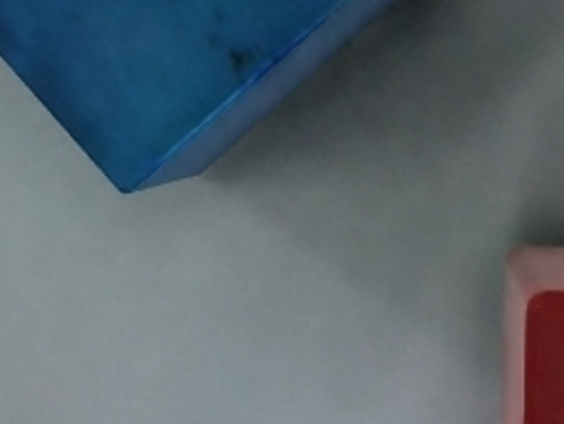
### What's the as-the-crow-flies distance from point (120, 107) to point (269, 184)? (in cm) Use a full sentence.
The distance of point (120, 107) from point (269, 184) is about 5.2 centimetres.

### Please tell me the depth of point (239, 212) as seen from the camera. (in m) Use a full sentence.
The camera is separated from point (239, 212) by 0.217 metres.

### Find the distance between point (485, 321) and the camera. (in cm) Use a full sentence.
The camera sees point (485, 321) at a depth of 21.4 centimetres.

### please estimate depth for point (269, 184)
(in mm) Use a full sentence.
The depth of point (269, 184) is 216 millimetres.

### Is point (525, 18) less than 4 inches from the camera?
No

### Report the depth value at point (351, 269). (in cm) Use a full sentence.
The camera is separated from point (351, 269) by 21.6 centimetres.

